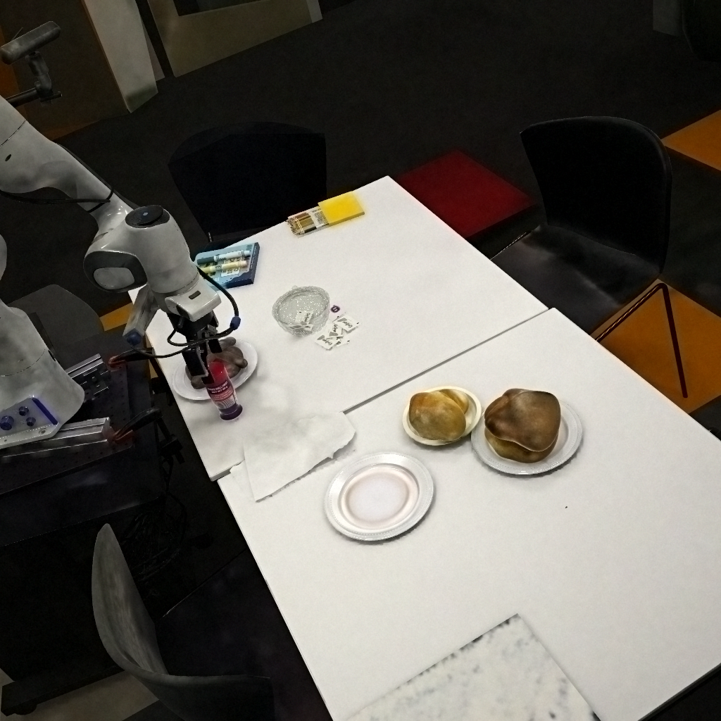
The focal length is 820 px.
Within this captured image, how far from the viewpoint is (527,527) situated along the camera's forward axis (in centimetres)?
129.4

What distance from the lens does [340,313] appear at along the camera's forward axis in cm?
181.5

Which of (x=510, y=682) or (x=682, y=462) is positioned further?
(x=682, y=462)

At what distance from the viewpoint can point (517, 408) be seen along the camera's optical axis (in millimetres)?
1348

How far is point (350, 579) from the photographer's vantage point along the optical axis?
51.07 inches

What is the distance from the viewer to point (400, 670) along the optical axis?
1165 millimetres

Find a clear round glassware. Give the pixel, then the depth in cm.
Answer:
[305,298], 175.1 cm

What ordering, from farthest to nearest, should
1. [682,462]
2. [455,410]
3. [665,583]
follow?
[455,410], [682,462], [665,583]

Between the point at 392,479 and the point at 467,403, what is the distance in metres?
0.197

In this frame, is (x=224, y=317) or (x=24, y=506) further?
(x=224, y=317)

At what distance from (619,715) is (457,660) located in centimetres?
22.2

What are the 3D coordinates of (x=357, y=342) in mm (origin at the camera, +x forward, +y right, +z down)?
(1731, -7, -38)

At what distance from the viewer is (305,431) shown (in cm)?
154.7

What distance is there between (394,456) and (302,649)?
1.237 feet

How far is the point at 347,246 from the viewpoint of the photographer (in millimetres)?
2014

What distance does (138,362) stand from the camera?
1.837m

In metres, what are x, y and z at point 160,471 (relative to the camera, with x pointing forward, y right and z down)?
(1.577, -0.383, 0.213)

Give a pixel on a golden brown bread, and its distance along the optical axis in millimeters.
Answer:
(431, 417), 1422 millimeters

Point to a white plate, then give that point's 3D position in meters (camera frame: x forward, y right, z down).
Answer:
[399,496], at (1.397, 0.066, 0.230)

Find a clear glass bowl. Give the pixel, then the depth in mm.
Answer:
(311,328), 1751 mm

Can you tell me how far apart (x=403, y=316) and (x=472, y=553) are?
2.053ft

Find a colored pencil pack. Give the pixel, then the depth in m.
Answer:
(342, 211), 2.123 m

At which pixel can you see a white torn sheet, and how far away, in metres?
(275, 455), 1.525 metres
